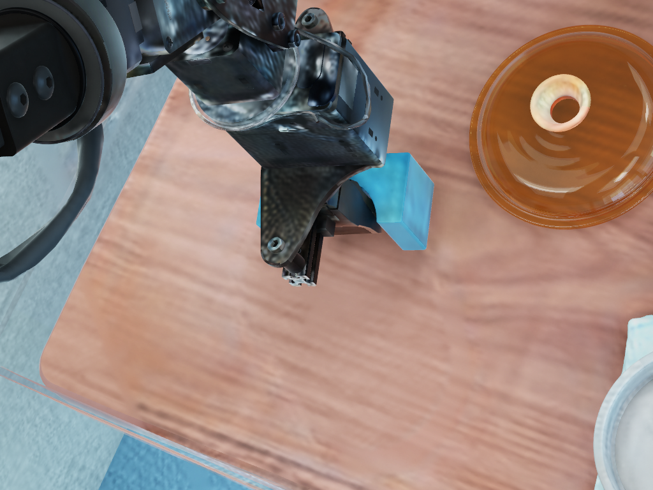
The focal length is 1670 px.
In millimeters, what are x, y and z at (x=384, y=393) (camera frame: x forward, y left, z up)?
(665, -23, -59)

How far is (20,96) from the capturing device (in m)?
0.42

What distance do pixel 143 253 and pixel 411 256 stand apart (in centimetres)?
12.6

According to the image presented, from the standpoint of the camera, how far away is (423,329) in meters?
0.67

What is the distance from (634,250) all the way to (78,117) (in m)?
0.27

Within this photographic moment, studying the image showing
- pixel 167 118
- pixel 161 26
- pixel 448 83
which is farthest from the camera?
pixel 167 118

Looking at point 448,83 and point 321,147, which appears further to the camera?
point 448,83

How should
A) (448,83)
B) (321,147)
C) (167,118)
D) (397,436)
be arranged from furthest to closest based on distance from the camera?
1. (167,118)
2. (448,83)
3. (397,436)
4. (321,147)

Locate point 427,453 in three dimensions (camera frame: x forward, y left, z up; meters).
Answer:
(0.649, -0.039, -0.081)

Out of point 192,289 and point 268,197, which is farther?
point 192,289

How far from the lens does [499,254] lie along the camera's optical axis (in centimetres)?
66.6

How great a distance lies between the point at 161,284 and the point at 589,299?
7.50 inches

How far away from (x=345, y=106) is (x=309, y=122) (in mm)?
14

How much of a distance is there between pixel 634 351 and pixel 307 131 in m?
0.15

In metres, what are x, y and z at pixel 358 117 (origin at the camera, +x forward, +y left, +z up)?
(0.576, -0.011, 0.044)

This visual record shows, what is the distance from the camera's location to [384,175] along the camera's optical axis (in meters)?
0.64

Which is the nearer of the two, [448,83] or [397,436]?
[397,436]

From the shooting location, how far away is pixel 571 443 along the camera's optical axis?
2.062 feet

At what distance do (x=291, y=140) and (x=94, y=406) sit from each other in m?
0.19

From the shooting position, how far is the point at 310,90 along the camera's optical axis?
564 mm

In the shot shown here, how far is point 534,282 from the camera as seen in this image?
2.152ft

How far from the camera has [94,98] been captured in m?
0.45

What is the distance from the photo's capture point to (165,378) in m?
0.71
